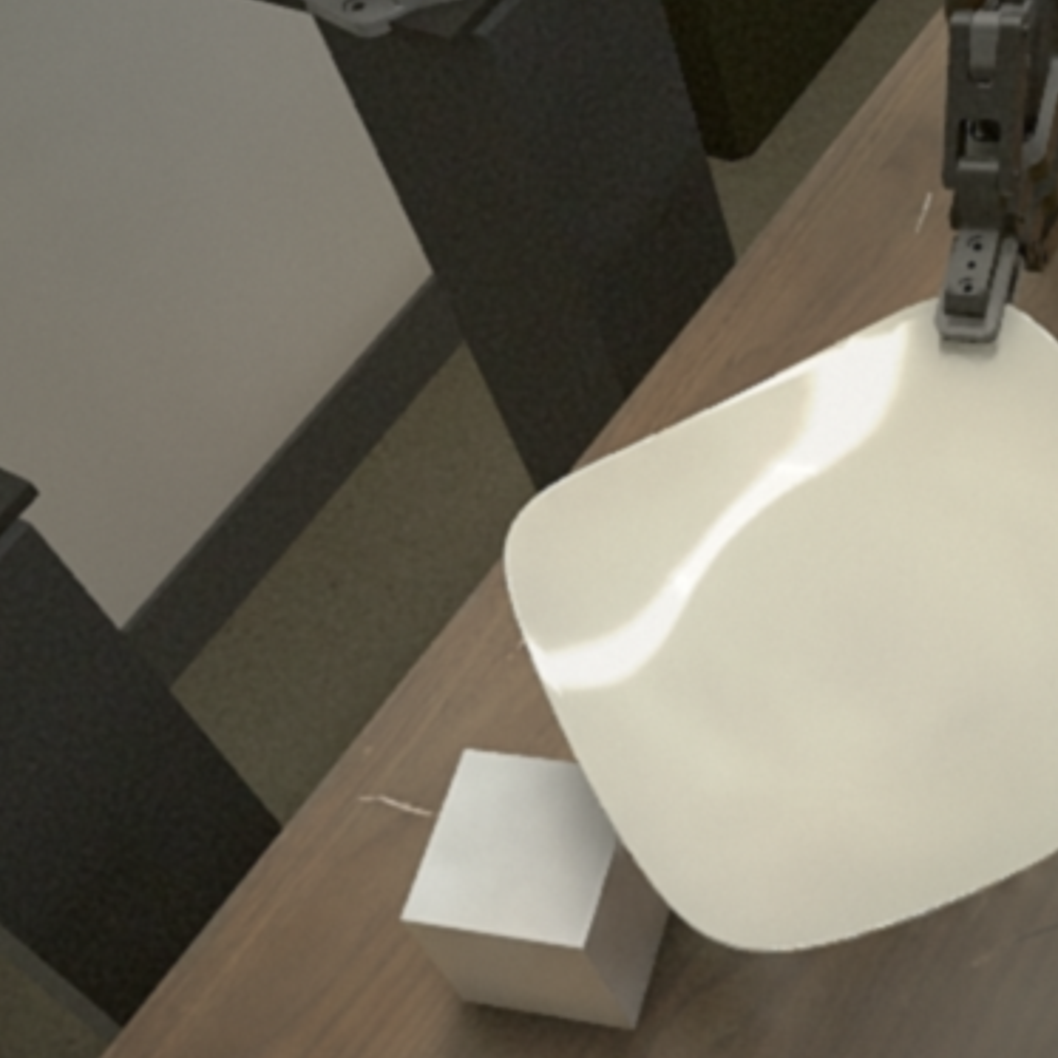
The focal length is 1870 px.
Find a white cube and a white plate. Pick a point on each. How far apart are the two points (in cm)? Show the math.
White cube: pixel (548, 906), depth ≈ 60.5 cm
White plate: pixel (804, 560), depth ≈ 62.7 cm
Difference across the image ≈ 14.0 cm
Depth difference = 62.7 - 60.5 = 2.2 cm
Distance = √(difference across the image² + depth difference²) = √(14.0² + 2.2²) = 14.2 cm
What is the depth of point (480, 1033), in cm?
65.6
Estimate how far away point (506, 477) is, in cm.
200.7
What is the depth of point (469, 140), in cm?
110.3
